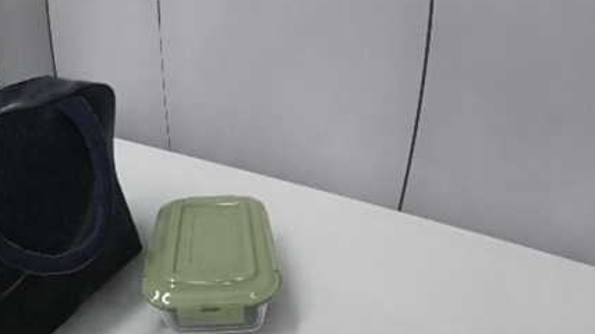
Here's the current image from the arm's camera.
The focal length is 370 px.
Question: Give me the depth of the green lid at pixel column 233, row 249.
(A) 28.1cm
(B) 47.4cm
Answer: (A) 28.1cm

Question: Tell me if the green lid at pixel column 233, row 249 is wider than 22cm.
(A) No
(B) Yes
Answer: (A) No

